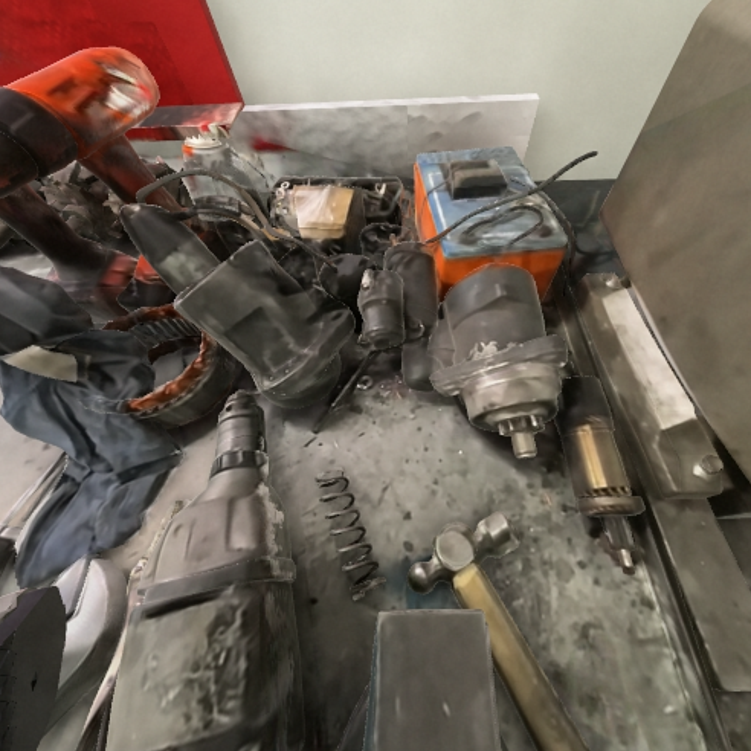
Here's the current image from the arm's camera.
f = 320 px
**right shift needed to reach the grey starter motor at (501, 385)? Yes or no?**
yes

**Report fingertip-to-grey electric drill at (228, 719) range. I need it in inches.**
7.6

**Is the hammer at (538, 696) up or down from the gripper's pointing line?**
down

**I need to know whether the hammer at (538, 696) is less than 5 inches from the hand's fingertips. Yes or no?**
no

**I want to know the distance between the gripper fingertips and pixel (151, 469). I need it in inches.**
13.0

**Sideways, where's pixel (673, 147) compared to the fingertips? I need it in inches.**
right: 7.5

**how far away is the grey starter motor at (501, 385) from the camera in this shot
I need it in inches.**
10.1

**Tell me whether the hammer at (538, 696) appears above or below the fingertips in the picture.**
below

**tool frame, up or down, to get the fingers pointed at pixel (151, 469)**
down

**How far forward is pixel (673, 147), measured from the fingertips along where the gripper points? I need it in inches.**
6.9

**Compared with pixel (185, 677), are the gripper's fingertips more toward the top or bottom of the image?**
top

